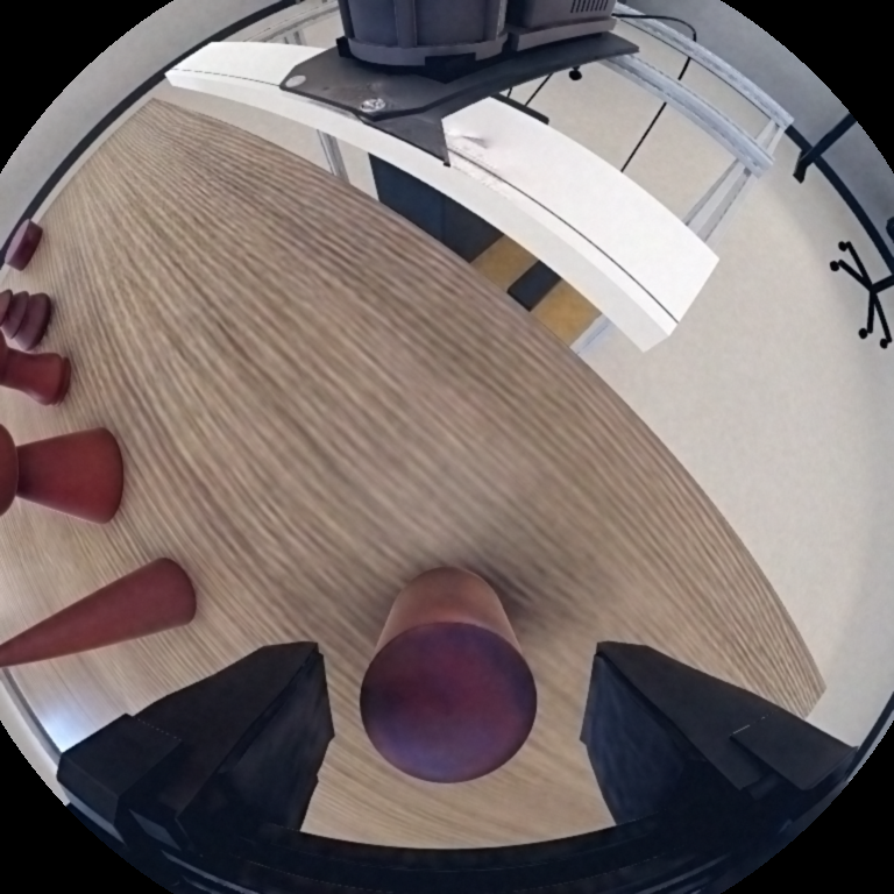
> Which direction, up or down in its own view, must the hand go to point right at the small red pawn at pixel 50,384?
up
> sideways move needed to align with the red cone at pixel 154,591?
8.9 cm left
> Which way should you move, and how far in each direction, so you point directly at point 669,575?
6.9 cm right, then 1.1 cm up
